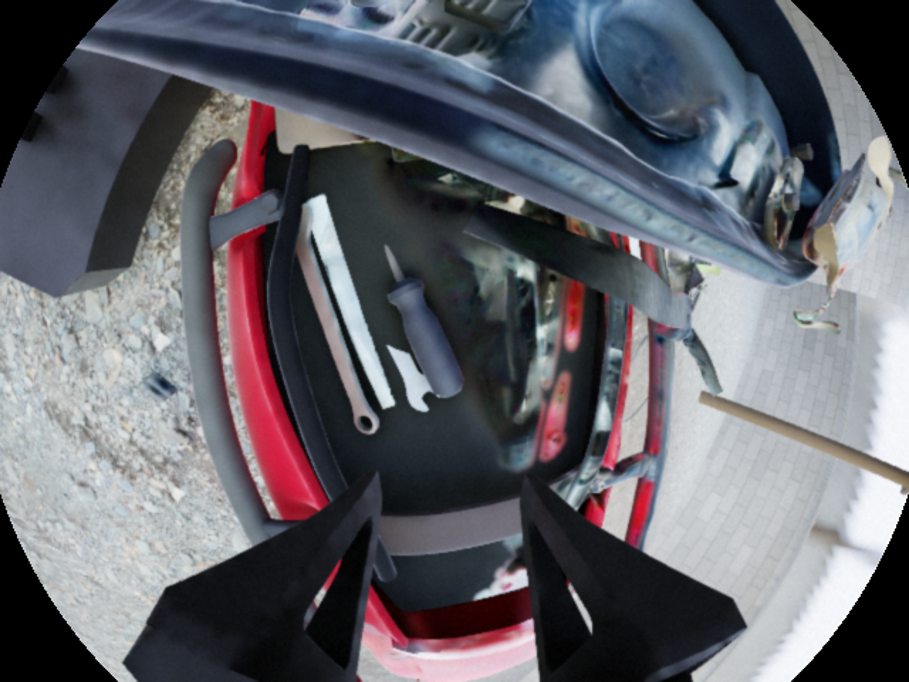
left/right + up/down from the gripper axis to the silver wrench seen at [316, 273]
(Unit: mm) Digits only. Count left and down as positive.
[78, -56]
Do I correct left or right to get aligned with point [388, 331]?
left
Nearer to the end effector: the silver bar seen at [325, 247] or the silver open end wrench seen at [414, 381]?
silver open end wrench
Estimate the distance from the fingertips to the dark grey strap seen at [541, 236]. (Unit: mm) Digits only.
113
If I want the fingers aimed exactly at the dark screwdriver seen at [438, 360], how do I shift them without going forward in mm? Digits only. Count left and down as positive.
[8, -8]
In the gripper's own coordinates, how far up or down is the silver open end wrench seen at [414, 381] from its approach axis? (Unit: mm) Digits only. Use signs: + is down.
11
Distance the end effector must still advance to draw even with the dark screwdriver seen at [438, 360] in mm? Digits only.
88
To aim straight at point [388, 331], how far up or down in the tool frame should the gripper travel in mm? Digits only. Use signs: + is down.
-19
